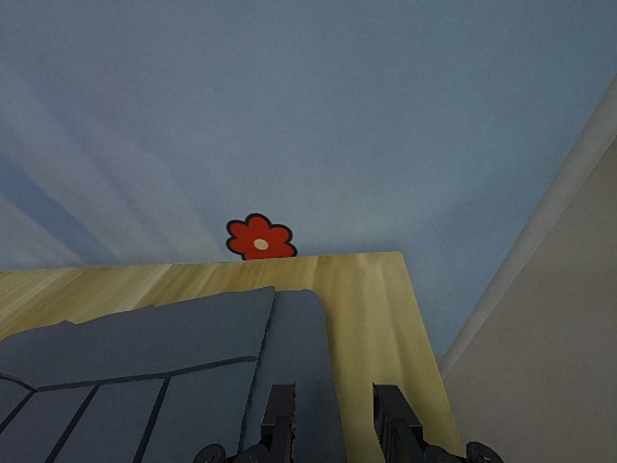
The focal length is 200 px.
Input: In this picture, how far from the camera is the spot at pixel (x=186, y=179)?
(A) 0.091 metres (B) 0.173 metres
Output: (B)
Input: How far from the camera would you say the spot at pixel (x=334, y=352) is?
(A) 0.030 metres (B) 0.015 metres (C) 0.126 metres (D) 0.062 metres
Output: (C)
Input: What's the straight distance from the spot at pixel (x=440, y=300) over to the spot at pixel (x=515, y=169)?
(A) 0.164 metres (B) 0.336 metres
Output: (A)
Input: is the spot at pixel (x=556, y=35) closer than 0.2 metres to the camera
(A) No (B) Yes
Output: (B)
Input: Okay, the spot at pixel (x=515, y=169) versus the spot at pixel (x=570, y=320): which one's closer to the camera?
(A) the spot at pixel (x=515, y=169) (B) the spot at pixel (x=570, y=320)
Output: (A)
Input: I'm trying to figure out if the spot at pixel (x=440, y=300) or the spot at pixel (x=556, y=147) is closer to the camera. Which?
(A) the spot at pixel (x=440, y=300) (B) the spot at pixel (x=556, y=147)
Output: (B)
